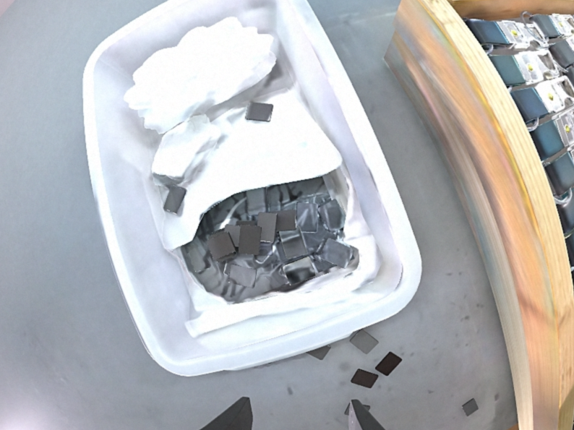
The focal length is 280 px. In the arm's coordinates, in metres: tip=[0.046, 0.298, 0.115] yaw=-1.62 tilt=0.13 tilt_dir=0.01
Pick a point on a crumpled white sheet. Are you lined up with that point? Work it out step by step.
Crumpled white sheet: at (194, 147)
Going straight down, the gripper lands at: (307, 327)
Error right in the image: about -0.076 m
Error up in the image: about 0.125 m
Image right, in the arm's axes = (cos(yaw), sin(yaw)) = (cos(-1.62), sin(-1.62)) = (-0.049, -0.999)
Image up, in the arm's axes = (-sin(yaw), cos(yaw)) = (0.999, -0.049)
Move = error right * image right + error up * image up = -0.076 * (-0.049, -0.999) + 0.125 * (0.999, -0.049) = (0.129, 0.070) m
Target = tip + move = (0.046, 0.298) + (0.129, 0.070) = (0.175, 0.368) m
Distance to move = sqrt(0.129^2 + 0.070^2) = 0.147 m
Lined up (within 0.02 m)? 0.147 >= 0.02, so no
